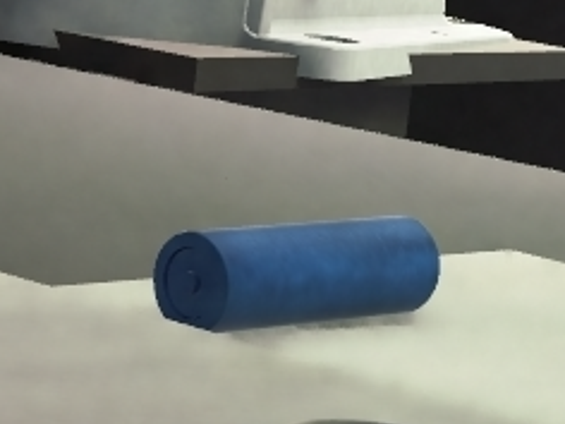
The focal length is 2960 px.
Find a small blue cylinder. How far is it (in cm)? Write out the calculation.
Position in the image: (242, 267)
Edges: (293, 222), (300, 323)
Size in pixels = √((300 − 293)² + (323 − 222)²) = 101 px
Actual size ≈ 1.5 cm
Distance = focal length × actual size / size in pixels = 2960 × 1.5 / 101 = 44.0 cm
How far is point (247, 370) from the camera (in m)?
0.33
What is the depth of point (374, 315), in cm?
44.7
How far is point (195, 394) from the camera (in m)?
0.32
